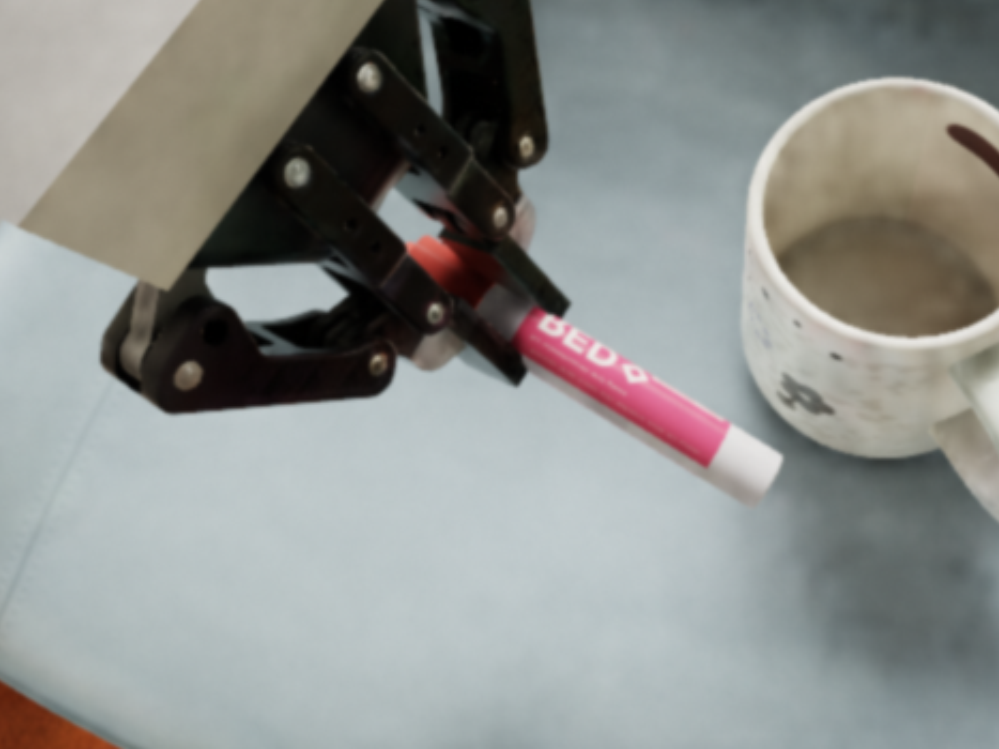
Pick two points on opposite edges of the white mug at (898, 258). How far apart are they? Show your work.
True size ~ 12.7 cm
Edge pixels: (884, 79), (914, 455)
Apparent size = sqrt((914 - 884)**2 + (455 - 79)**2) = 377 px
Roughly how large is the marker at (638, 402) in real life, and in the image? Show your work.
True size ~ 9.1 cm
Edge pixels: (479, 305), (772, 485)
Apparent size = sqrt((772 - 479)**2 + (485 - 305)**2) = 344 px
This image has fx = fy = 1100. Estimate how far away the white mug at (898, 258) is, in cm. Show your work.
Distance from the camera = focal length * true size / apparent size = 1100 * 12.7 / 377 = 37.1 cm
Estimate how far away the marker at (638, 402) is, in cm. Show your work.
Distance from the camera = focal length * true size / apparent size = 1100 * 9.1 / 344 = 29.1 cm
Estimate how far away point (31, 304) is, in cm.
39.8
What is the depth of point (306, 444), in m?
0.41
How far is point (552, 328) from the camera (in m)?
0.30
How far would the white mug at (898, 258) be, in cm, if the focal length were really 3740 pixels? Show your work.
Distance from the camera = focal length * true size / apparent size = 3740 * 12.7 / 377 = 126.0 cm
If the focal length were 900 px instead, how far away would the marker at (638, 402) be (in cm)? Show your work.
Distance from the camera = focal length * true size / apparent size = 900 * 9.1 / 344 = 23.8 cm
